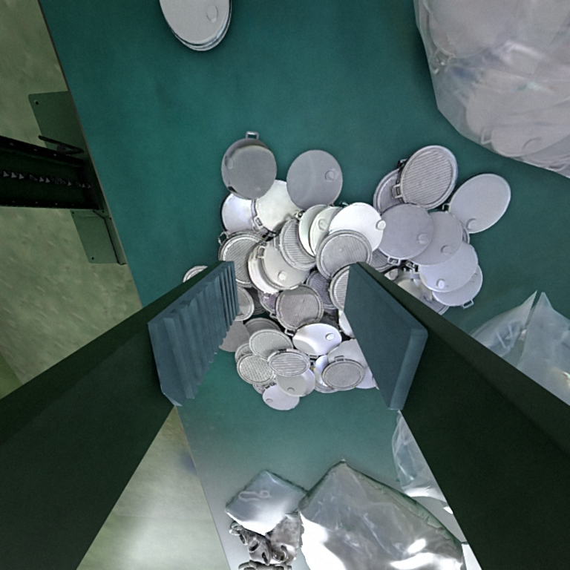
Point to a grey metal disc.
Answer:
(303, 185)

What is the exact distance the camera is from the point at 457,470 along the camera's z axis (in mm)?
30

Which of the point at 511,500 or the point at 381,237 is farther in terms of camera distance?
the point at 381,237

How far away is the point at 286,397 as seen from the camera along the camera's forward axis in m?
0.215

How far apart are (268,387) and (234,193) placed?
19.4 cm

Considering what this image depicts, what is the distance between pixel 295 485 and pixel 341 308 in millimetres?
297

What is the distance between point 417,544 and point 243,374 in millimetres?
322

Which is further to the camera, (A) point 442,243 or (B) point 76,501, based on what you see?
(A) point 442,243

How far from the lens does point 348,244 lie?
142mm

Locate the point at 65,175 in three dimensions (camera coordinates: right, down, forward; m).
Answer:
(-0.630, -0.315, 0.552)

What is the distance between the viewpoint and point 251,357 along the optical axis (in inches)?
7.68

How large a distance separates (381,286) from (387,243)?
111mm

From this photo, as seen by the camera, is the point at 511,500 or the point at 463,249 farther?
the point at 463,249

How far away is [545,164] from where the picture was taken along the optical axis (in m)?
0.130

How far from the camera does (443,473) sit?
32mm

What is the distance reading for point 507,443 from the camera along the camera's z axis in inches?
0.90

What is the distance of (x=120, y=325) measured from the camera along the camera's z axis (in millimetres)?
37

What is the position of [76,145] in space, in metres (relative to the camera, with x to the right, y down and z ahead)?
(-0.655, -0.438, 0.604)
